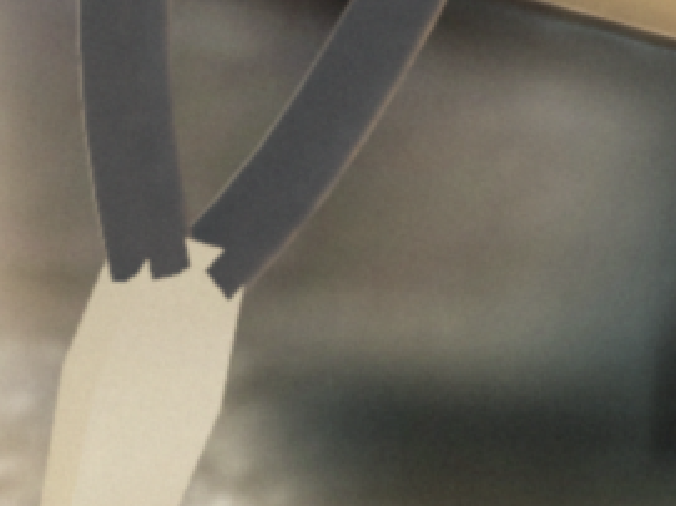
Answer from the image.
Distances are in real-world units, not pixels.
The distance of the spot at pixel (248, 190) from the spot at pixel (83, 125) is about 0.02m.
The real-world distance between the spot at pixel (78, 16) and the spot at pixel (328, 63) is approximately 0.03m.
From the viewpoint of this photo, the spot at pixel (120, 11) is 0.14m away.
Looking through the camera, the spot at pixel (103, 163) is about 0.14m away.
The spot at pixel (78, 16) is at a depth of 0.14m.
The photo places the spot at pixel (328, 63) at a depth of 0.16m.
